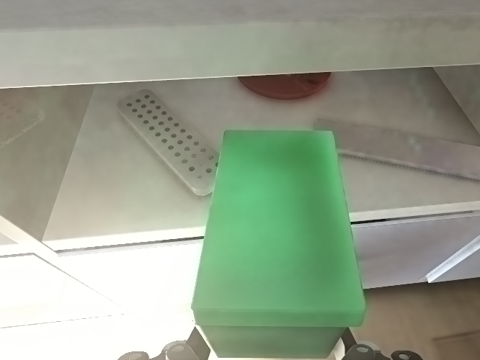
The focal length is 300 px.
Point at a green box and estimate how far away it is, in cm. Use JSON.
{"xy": [294, 227], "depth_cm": 16.4}
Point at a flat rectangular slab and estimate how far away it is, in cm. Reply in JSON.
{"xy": [352, 135], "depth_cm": 37.1}
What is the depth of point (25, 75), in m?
0.151
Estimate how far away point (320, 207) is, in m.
0.174
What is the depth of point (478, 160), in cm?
35.2
